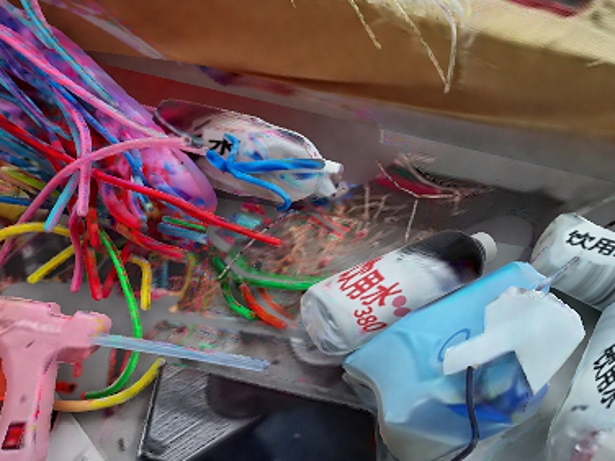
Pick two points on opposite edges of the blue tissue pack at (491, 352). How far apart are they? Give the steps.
Physical size ≈ 13.9 cm
Edge pixels: (378, 417), (570, 307)
Size in pixels = √((570 - 378)² + (417 - 307)²) = 221 px
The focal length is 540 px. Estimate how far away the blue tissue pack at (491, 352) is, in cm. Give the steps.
Distance from the camera = focal length · physical size / size in pixels = 540 · 13.9 / 221 = 34.0 cm
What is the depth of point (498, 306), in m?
0.348
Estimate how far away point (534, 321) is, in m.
0.343
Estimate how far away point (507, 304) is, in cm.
34.8
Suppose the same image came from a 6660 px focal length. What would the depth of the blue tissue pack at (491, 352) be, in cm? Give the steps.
Distance from the camera = focal length · physical size / size in pixels = 6660 · 13.9 / 221 = 418.9 cm
